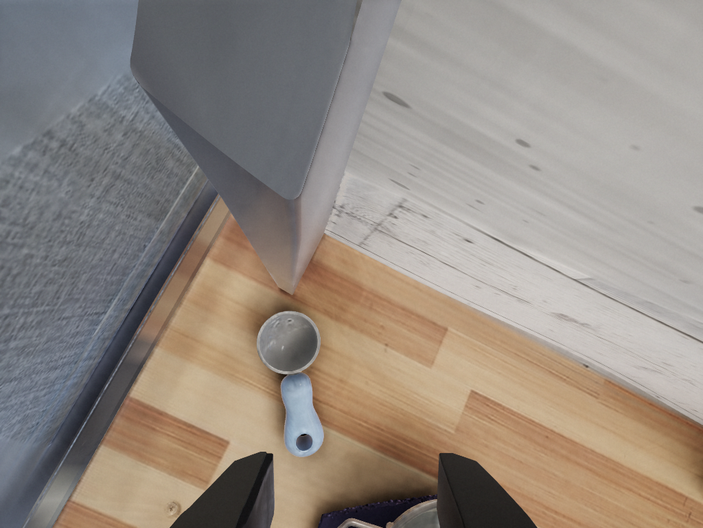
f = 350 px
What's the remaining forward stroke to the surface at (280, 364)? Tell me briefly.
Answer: Still 9.3 cm.
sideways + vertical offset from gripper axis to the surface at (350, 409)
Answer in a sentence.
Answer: Shift 0.2 cm left and 4.1 cm down.
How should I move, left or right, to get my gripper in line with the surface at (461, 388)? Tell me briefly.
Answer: From what I can see, right.
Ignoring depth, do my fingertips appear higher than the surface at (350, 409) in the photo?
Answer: No.
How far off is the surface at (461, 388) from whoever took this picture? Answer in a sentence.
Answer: That's 23.3 cm.
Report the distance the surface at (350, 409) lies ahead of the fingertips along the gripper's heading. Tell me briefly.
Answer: Approximately 10.0 cm.
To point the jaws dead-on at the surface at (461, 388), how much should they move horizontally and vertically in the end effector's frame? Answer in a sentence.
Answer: Move the gripper 7.2 cm right and 3.4 cm down.
